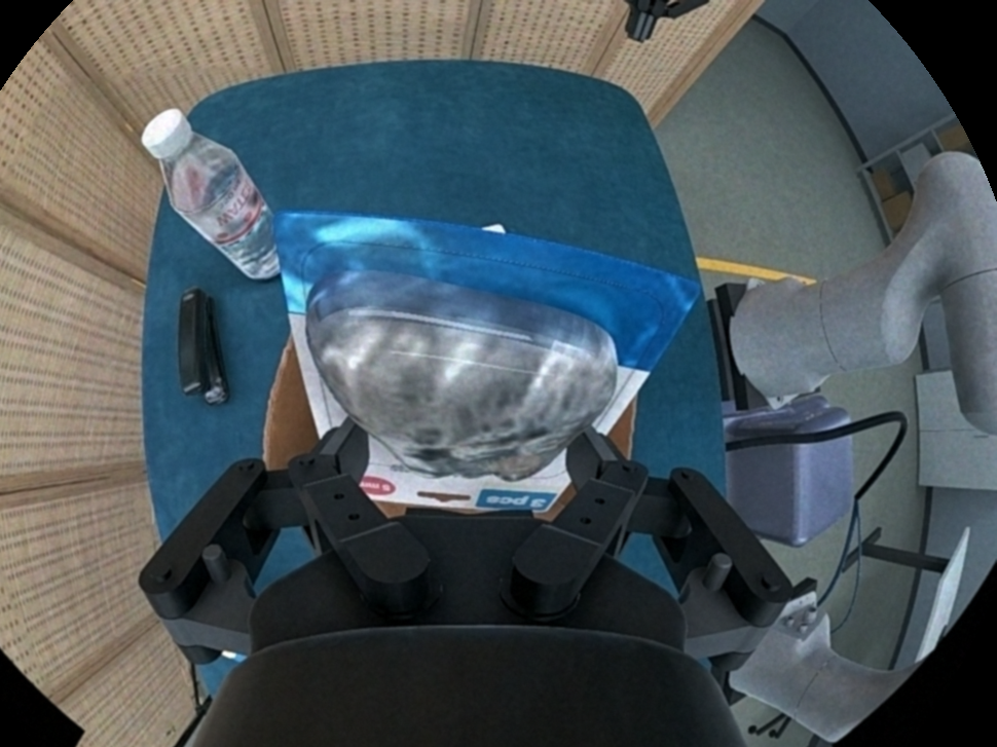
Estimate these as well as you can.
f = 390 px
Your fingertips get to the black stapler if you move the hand 10.5 inches left, 1.1 inches up and 6.5 inches forward.
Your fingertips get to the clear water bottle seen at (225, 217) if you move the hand 7.3 inches left, 4.8 inches up and 4.7 inches forward.
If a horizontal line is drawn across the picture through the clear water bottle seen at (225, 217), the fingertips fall below it.
